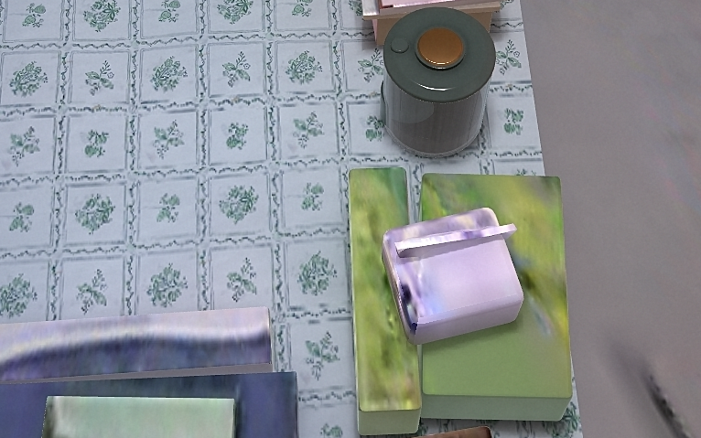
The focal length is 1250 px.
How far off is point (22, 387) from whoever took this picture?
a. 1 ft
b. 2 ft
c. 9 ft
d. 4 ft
d
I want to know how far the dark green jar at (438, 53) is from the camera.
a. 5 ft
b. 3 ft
a
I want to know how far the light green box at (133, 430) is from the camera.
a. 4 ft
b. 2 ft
a
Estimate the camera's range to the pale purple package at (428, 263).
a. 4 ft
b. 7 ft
a
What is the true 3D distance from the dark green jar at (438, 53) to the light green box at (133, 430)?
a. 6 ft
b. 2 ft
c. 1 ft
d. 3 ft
b
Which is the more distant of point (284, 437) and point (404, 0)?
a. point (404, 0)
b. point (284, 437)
a
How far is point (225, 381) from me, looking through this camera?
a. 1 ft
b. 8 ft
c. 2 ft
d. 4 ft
d
